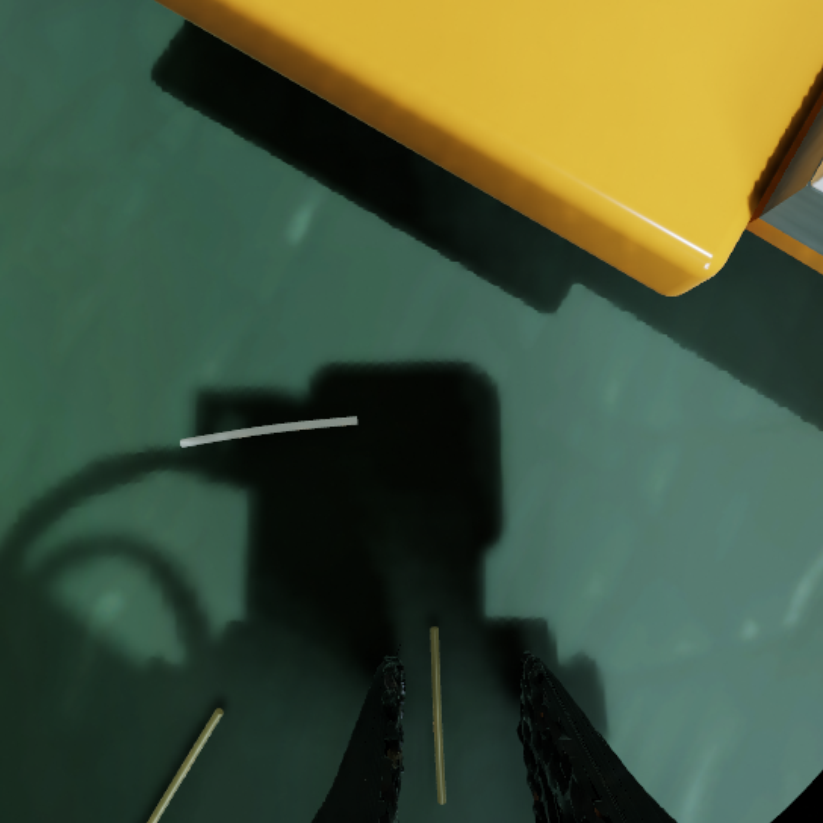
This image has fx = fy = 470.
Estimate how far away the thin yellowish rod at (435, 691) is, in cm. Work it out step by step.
True size ≈ 3.8 cm
Endpoints: (433, 626), (441, 804)
Size in the image = √((441 - 433)² + (804 - 626)²) = 178 px
Distance from the camera = focal length × true size / size in the image = 470 × 3.8 / 178 = 10.0 cm
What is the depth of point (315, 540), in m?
0.110
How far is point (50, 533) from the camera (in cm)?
11.0
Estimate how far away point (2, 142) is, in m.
0.118
